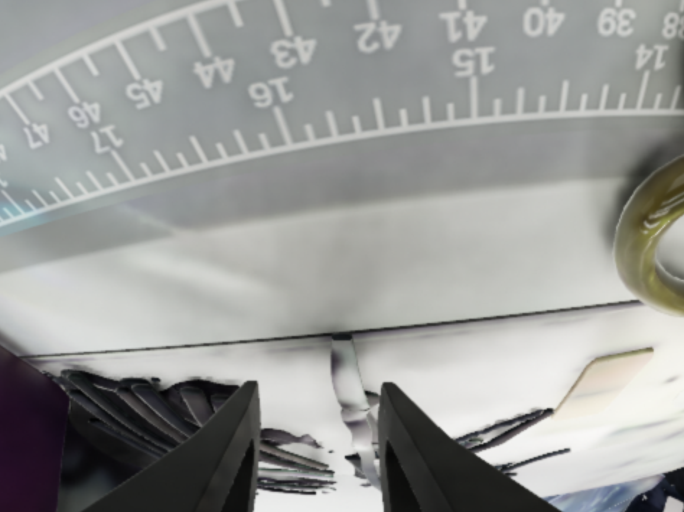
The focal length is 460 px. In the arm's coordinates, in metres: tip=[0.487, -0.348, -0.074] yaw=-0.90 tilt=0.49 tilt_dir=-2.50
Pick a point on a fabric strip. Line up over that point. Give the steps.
Fabric strip: at (342, 382)
Where the gripper would land: (320, 363)
Gap right in the image ≈ 0.007 m
Gap up in the image ≈ -0.004 m
Image right, in the arm's axes = (cos(yaw), sin(yaw)) = (cos(-0.90), sin(-0.90)) = (0.622, -0.783)
Image up, in the arm's axes = (-sin(yaw), cos(yaw)) = (0.783, 0.622)
Move = gap right × image right + gap up × image up = 0.007 × (0.622, -0.783) + (-0.004) × (0.783, 0.622) = (0.001, -0.008) m
Target = tip + move = (0.487, -0.348) + (0.001, -0.008) = (0.488, -0.356) m
Distance to move = √(0.001² + (-0.008)²) = 0.008 m
Lined up already (within 0.02 m)? 0.008 < 0.02, so yes
